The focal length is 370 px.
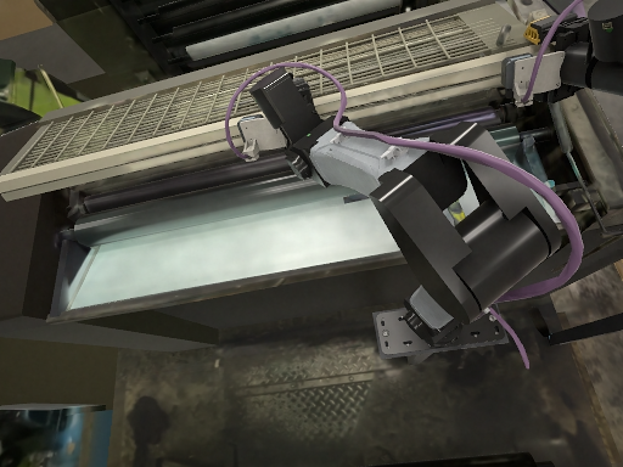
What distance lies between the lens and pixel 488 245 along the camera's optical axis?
26.1 centimetres

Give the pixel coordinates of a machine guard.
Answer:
[88, 142]

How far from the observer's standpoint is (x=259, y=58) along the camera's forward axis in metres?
0.807

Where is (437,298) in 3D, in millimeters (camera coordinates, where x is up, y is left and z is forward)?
(-54, -104, 301)

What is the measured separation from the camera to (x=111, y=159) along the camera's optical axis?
698 mm

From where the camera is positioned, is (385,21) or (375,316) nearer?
(375,316)

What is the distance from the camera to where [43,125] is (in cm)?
88.2

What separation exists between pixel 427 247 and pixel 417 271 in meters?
0.049

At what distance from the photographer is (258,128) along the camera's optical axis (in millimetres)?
594

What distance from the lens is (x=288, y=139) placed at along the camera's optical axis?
505 millimetres

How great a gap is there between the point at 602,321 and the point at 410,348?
2.763 ft

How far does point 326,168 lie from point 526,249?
0.722ft

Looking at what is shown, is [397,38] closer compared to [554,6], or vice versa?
[397,38]

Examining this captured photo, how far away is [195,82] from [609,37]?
0.730m

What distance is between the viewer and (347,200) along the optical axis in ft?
2.770

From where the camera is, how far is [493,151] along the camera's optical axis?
256mm

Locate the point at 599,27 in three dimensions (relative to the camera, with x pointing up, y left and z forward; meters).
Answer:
(0.243, -0.339, 0.431)
